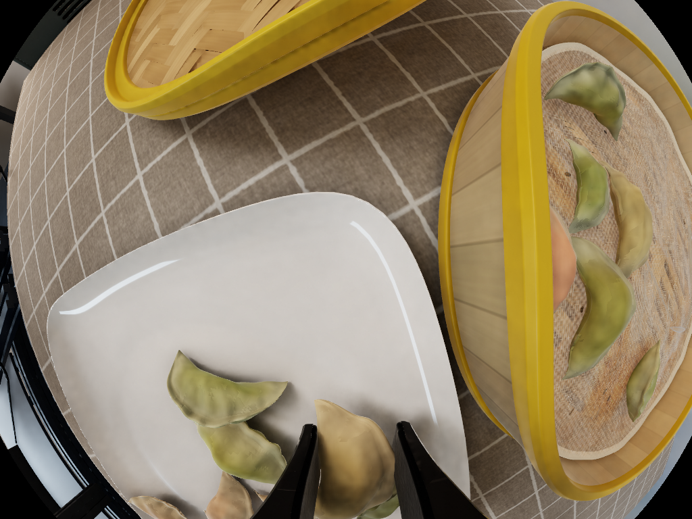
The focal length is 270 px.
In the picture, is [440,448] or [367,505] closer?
[367,505]

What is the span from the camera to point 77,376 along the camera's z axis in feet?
0.342

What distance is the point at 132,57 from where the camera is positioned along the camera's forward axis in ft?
0.337

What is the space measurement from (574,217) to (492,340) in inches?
2.32

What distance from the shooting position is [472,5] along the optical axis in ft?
0.384

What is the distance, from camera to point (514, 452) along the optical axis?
11.6 centimetres

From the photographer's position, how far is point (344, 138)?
11.8 centimetres

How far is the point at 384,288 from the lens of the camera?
10.1 centimetres

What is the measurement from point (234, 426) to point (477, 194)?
0.140m

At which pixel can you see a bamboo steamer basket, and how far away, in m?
(515,334), 0.056 m

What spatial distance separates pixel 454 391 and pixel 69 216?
26.6 centimetres

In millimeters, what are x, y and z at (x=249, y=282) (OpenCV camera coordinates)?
(-40, 9, 106)

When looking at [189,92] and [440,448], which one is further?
[440,448]

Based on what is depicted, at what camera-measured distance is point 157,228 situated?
0.120 m

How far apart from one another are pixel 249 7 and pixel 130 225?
0.131 metres

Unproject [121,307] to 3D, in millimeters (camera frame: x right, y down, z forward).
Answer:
(-121, 26, 107)

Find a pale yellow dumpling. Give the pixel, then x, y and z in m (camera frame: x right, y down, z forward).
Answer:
(353,480), at (0.002, 0.076, 0.070)

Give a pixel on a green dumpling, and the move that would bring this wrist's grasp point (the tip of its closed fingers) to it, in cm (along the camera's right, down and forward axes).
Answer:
(592, 269), offset (8.8, -6.6, -1.9)

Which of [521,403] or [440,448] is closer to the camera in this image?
[521,403]

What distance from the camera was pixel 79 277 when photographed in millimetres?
121
